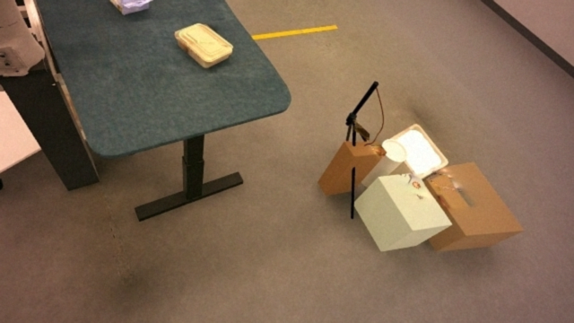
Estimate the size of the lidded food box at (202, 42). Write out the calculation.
True size ≈ 19.2 cm
Edge pixels: (184, 27), (222, 60)
Size in pixels = sqrt((222 - 184)^2 + (60 - 27)^2) = 50 px
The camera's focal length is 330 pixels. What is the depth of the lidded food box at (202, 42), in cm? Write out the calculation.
Distance = focal length * true size / size in pixels = 330 * 19.2 / 50 = 126.7 cm
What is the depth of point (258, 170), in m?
1.917
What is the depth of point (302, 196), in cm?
189.0
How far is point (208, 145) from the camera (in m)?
1.924
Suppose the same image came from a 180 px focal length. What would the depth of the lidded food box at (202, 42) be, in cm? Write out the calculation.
Distance = focal length * true size / size in pixels = 180 * 19.2 / 50 = 69.1 cm
